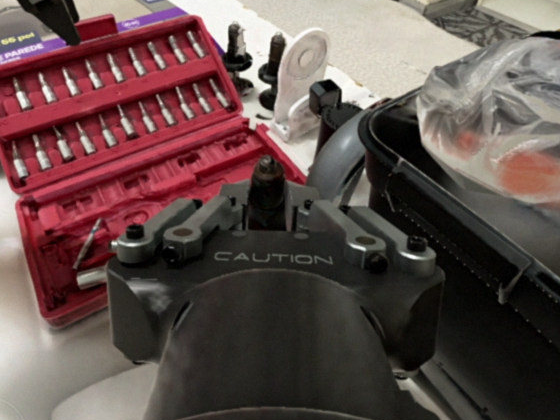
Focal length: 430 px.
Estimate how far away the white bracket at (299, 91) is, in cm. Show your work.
Real span ≈ 11.3 cm
Opposite edges: (292, 139), (309, 28)
Span in pixels = √((309 − 292)² + (139 − 28)²) = 112 px
Depth = focal length × real span / span in pixels = 430 × 11.3 / 112 = 43.4 cm
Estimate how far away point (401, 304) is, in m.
0.106
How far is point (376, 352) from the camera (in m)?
0.078
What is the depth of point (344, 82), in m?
0.534
